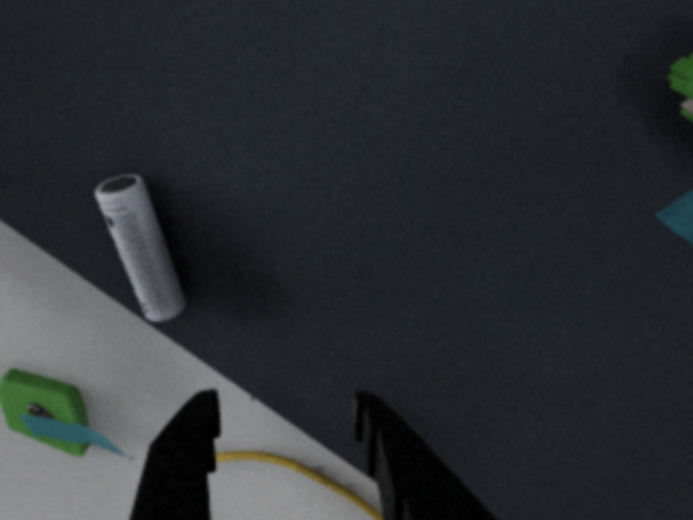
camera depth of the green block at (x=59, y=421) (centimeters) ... 20.9
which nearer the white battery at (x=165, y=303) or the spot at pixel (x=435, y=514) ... spot at pixel (x=435, y=514)
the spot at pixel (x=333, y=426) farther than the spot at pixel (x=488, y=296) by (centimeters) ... 4.8
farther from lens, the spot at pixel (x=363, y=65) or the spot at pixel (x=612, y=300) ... spot at pixel (x=612, y=300)
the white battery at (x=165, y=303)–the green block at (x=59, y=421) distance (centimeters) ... 11.5
